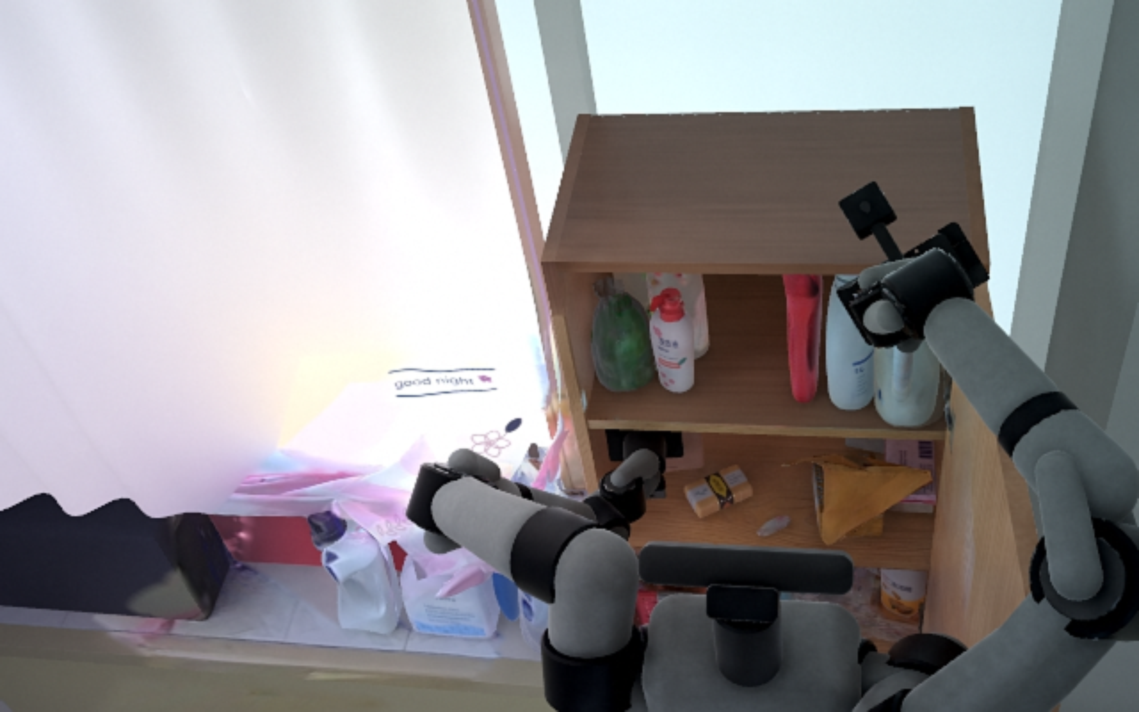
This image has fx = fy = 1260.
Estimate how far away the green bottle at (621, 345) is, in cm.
173.8
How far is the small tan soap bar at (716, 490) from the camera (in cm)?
191.1
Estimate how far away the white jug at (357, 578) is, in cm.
206.4
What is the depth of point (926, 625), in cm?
182.1
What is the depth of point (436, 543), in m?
1.351
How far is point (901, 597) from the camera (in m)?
1.974
